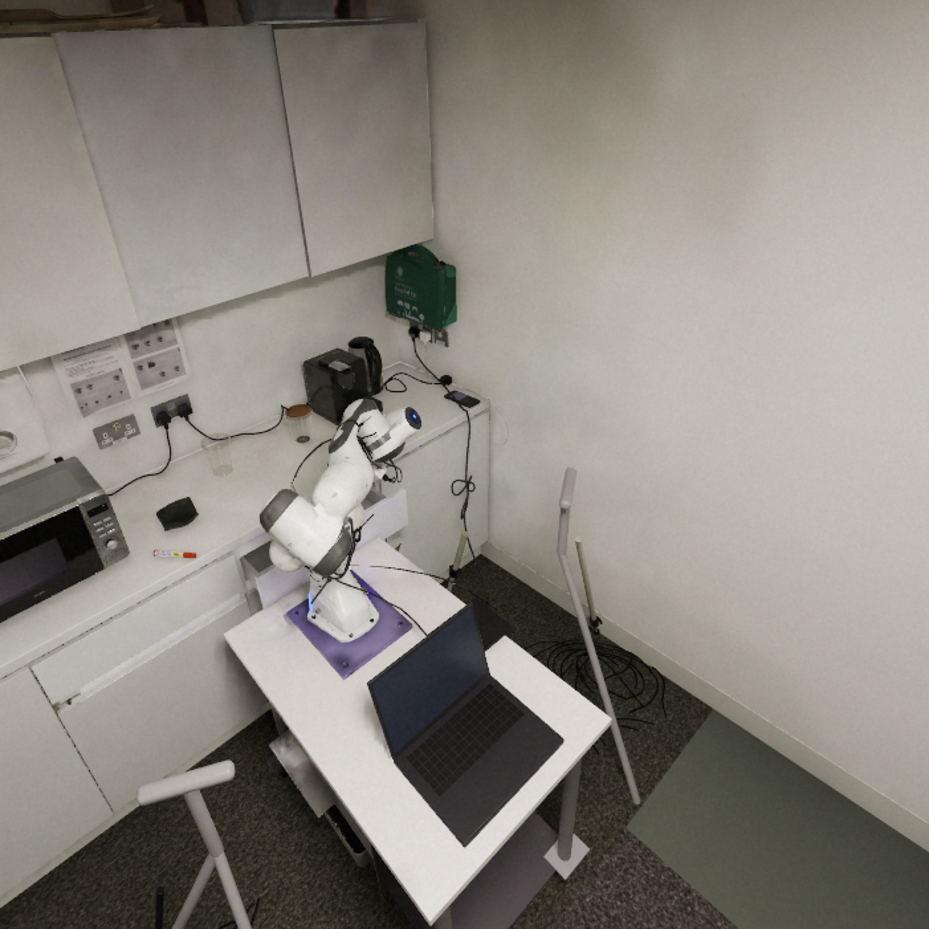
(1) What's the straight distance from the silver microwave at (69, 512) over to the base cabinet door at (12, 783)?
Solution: 0.8 meters
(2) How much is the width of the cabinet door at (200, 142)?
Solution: 0.6 meters
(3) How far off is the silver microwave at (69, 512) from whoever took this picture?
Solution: 1.6 meters
